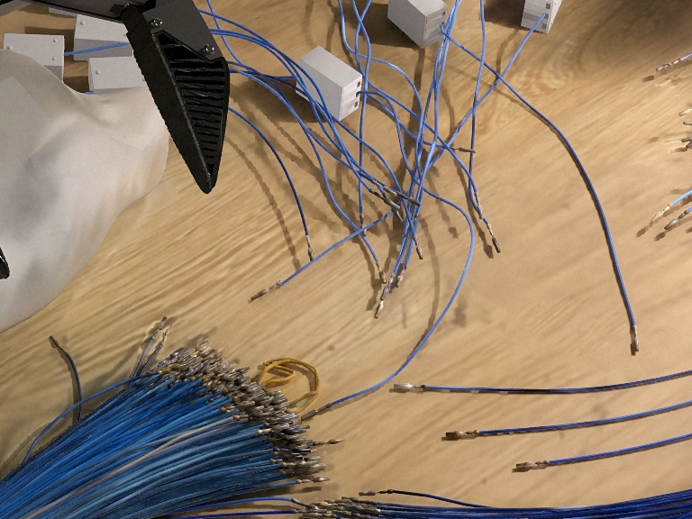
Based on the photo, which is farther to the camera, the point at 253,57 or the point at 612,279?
the point at 253,57

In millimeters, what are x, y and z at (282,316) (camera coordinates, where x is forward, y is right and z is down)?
(1217, -32, 29)

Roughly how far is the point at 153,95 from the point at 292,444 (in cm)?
19.9

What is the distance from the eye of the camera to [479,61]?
4.430ft

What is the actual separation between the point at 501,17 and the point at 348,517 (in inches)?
14.91

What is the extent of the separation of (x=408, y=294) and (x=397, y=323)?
0.83 inches

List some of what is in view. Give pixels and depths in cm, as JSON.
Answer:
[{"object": "yellow rubber band", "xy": [317, 386], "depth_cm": 118.4}]

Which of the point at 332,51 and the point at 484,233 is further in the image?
the point at 332,51

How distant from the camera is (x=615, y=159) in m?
1.32

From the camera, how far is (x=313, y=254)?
1241 mm

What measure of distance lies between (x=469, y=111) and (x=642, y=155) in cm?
9.7

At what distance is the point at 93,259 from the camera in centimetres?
123.2

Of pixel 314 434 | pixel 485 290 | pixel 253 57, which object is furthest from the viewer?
pixel 253 57

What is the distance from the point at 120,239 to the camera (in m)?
1.24

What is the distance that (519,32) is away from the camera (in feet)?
4.54

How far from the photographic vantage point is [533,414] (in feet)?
3.90

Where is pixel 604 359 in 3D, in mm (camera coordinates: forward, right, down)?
(1217, 129, 50)

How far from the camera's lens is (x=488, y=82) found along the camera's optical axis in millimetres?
1353
